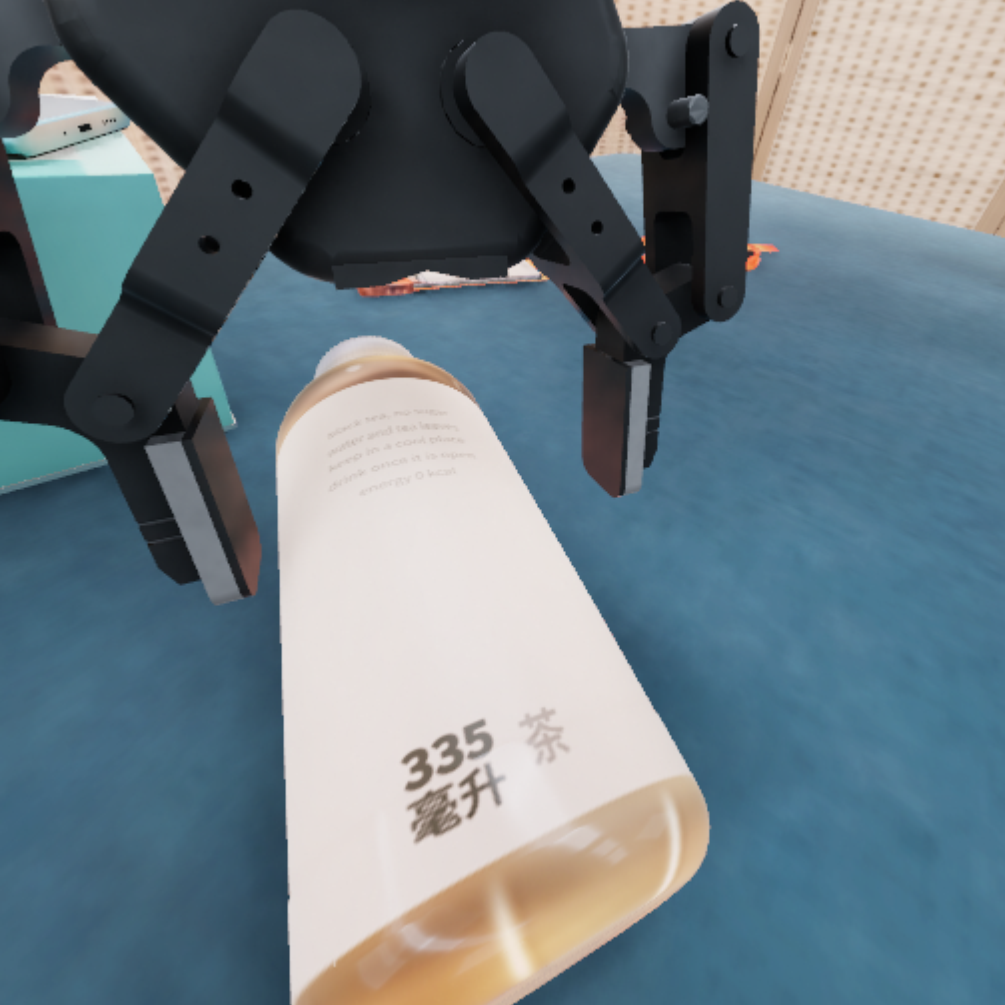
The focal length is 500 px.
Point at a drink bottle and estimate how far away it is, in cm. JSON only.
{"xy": [514, 844], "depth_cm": 6.2}
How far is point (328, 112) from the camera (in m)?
0.067
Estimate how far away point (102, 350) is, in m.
0.073
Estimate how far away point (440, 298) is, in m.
0.341
